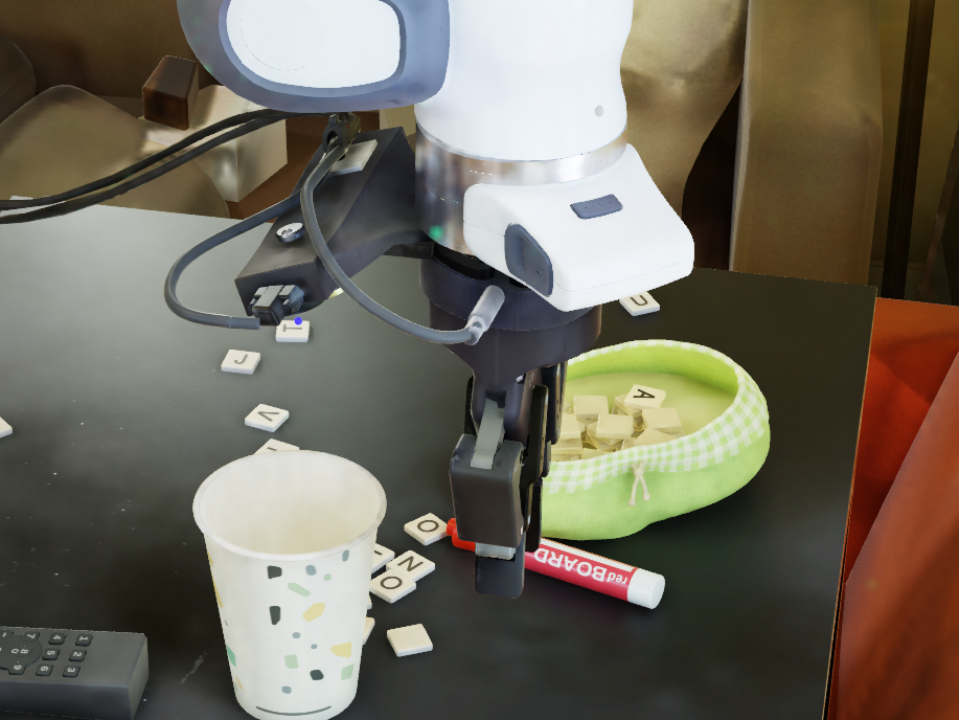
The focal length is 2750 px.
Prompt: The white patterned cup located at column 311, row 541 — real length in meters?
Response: 0.13 m

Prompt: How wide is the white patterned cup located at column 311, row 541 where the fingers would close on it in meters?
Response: 0.07 m

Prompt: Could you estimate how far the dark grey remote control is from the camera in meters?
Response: 1.30 m

